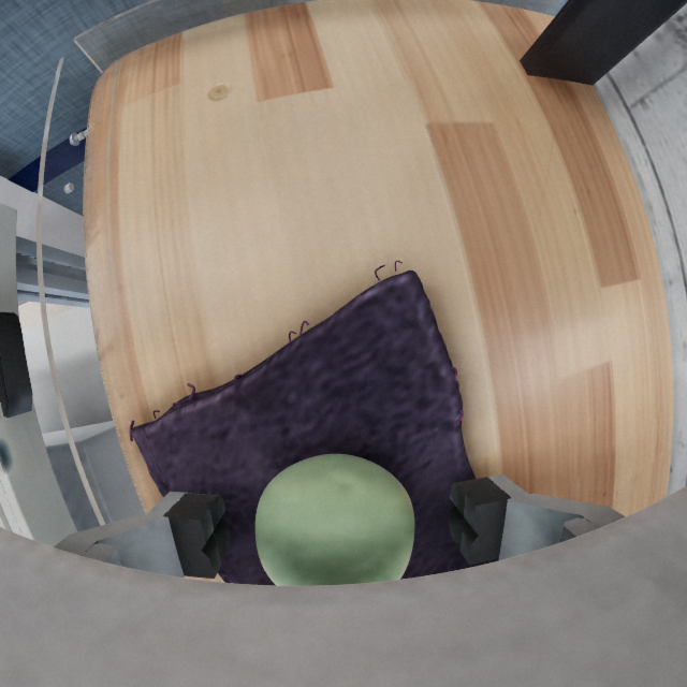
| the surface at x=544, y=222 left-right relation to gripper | right |
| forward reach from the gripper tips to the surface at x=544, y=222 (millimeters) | 24 |
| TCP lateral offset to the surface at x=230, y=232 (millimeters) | left 35 |
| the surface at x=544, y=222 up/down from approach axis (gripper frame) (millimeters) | up 92 |
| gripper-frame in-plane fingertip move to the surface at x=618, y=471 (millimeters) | right 128 and down 12 |
